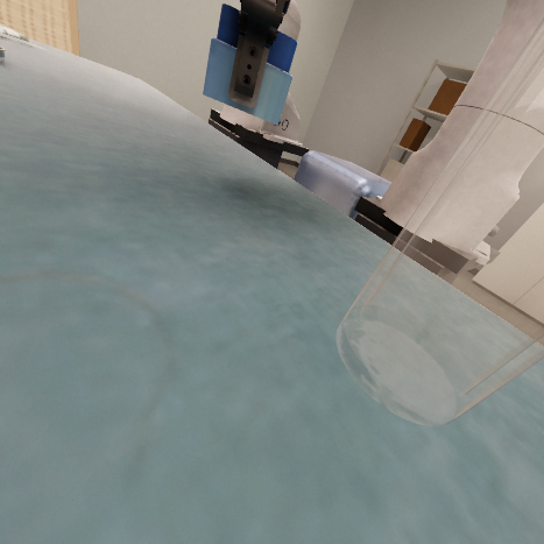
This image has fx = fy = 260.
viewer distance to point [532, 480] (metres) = 0.10
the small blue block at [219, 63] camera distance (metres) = 0.21
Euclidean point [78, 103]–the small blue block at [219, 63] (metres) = 0.25
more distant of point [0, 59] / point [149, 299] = point [0, 59]
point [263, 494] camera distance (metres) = 0.07
